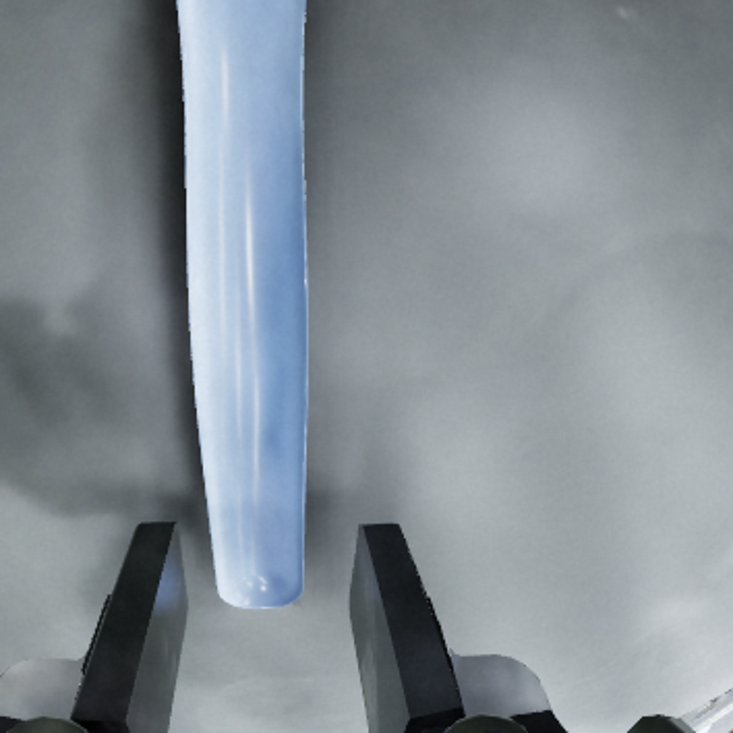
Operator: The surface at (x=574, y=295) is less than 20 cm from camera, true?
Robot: yes
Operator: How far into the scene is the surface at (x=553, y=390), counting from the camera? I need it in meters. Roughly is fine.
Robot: 0.09 m
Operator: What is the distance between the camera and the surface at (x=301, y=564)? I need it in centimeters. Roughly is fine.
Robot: 9 cm
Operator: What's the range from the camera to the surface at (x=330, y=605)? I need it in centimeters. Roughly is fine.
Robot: 10 cm
